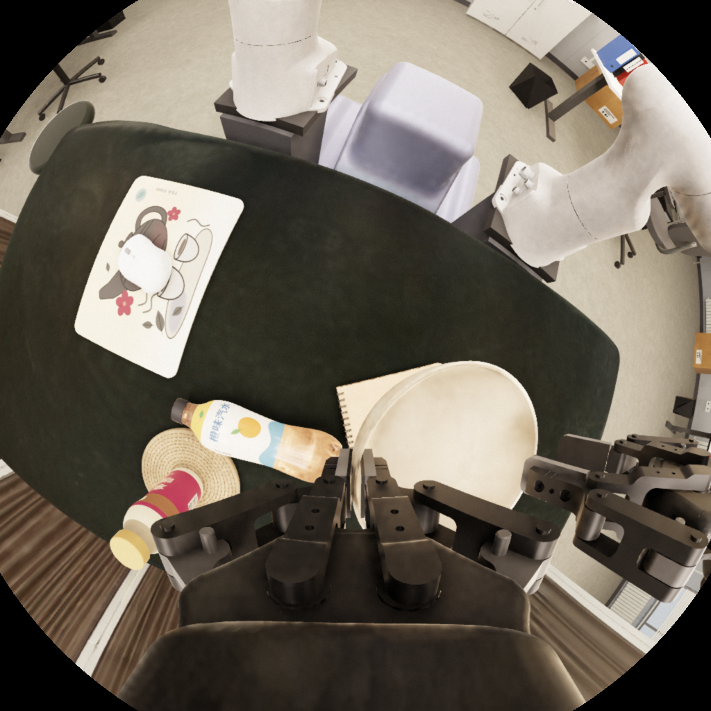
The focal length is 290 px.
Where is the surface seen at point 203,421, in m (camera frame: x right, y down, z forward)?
(-0.172, 0.075, 0.286)

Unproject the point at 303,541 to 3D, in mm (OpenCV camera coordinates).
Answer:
(-13, 45, 59)

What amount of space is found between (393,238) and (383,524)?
382 mm

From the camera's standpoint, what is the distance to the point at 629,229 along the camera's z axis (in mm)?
224

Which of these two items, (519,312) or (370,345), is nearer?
(370,345)

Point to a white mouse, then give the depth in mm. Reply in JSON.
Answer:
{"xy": [139, 257], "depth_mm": 284}

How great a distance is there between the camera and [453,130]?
367 mm

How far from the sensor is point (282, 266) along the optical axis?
35.6 cm

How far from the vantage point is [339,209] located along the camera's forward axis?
367mm

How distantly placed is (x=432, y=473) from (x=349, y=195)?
1.207 feet

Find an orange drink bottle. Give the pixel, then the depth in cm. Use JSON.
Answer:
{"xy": [253, 445], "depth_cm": 29.7}

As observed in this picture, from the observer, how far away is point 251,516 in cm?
8.2

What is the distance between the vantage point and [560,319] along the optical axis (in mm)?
457

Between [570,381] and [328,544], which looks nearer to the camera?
[328,544]

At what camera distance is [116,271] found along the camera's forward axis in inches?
11.87

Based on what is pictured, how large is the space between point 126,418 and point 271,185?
0.396 metres

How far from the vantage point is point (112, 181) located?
28.8 centimetres

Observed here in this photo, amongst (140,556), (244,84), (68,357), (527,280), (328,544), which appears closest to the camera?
(328,544)

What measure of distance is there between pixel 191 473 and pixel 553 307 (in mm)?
659
